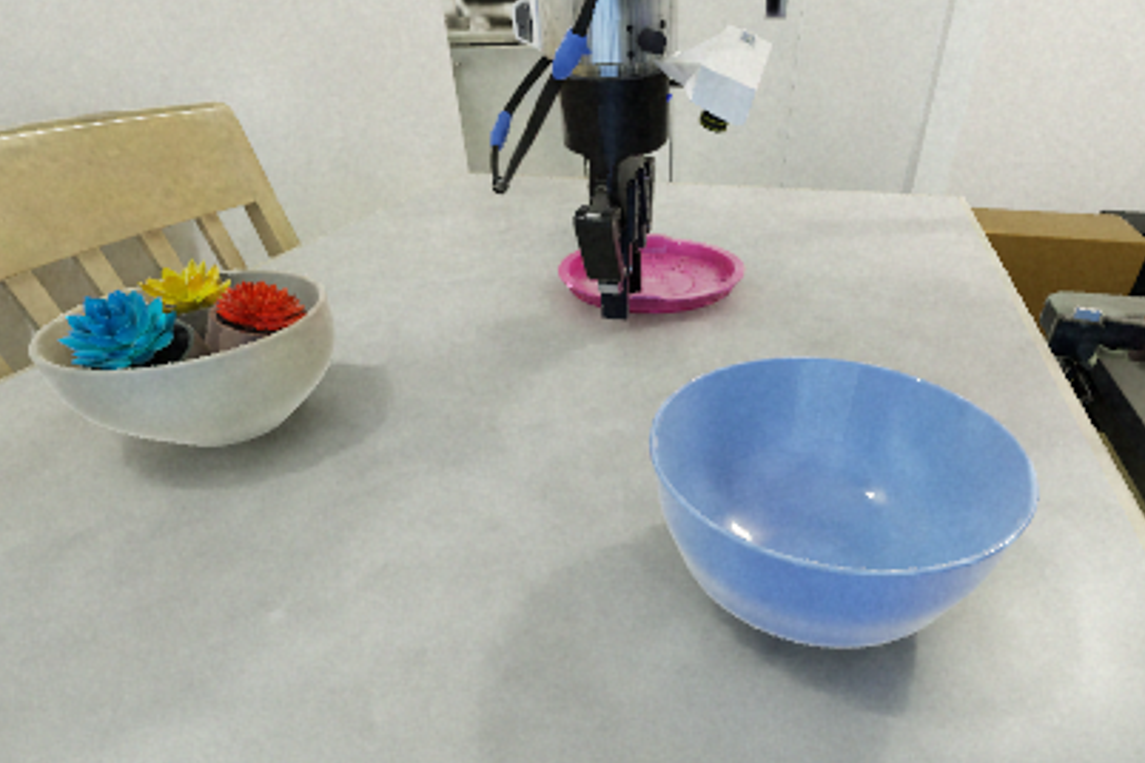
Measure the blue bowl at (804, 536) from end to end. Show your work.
Physical size ≈ 13.7 cm
Edges: (660, 502), (1036, 502)
Size in the image = 1036 − 660 = 376 px
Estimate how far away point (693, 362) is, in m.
0.471
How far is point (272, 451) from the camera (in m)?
0.384
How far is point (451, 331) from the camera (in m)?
0.522
